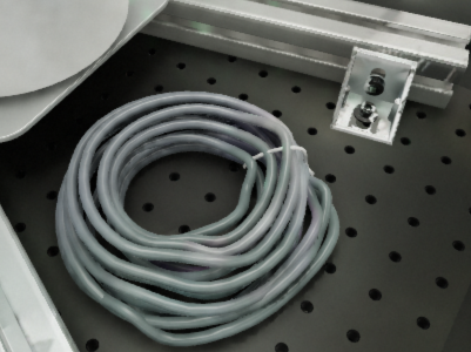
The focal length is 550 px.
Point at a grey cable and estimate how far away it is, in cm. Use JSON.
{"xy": [230, 129], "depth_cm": 31.7}
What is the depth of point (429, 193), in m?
0.326
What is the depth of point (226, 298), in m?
0.282
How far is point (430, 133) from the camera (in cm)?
34.5
